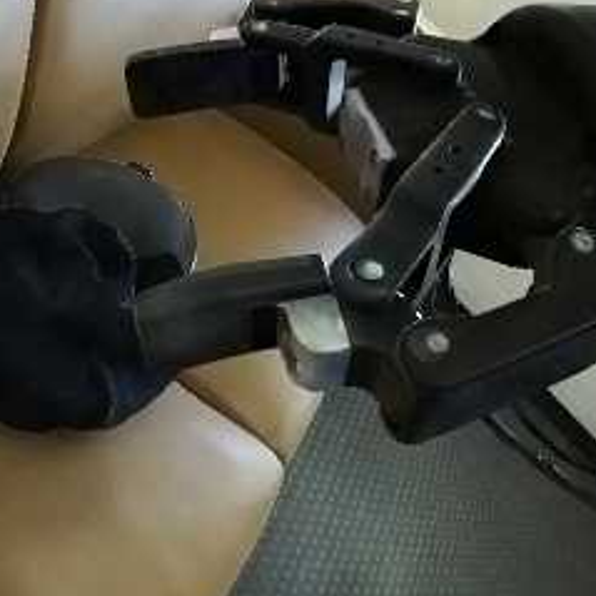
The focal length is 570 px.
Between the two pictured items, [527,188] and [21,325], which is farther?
[21,325]

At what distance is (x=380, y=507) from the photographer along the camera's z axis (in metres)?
1.314

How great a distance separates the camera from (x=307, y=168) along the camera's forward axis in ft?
3.629

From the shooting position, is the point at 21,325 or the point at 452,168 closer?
the point at 452,168

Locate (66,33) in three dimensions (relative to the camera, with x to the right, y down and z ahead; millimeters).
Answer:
(-242, -274, 510)

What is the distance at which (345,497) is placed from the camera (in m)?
1.267

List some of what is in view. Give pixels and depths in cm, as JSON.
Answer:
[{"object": "black cloth", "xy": [61, 275], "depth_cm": 48.1}]

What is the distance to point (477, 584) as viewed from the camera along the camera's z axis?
4.475ft

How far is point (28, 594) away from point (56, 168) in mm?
466

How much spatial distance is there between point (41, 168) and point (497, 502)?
1571 millimetres

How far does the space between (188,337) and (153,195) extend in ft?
1.968

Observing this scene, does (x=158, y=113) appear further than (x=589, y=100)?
Yes

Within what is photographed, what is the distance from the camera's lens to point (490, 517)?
1546 mm

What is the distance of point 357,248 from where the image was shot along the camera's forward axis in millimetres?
107

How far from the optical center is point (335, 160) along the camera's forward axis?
42.33 inches

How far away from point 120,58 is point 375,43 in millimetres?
574

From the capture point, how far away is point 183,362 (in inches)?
4.44

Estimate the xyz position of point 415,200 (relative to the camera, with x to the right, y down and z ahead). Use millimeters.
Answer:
(24, -19, 111)
